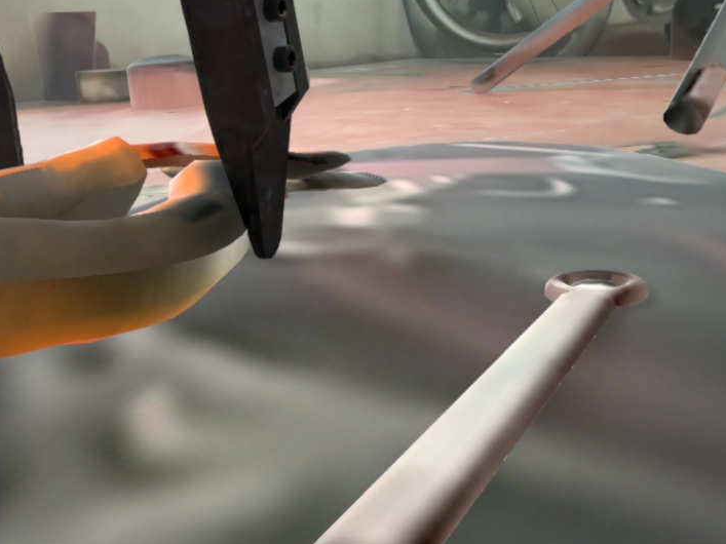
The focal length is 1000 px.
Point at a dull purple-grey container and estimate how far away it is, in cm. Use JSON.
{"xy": [62, 50], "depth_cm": 168.1}
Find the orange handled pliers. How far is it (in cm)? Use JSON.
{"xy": [54, 262], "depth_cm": 15.6}
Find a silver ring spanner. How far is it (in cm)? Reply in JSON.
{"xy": [389, 535], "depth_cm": 12.0}
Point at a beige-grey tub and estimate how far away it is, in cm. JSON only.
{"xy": [109, 80], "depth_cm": 163.8}
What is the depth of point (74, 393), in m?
0.206
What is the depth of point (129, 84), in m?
1.505
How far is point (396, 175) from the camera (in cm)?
45.1
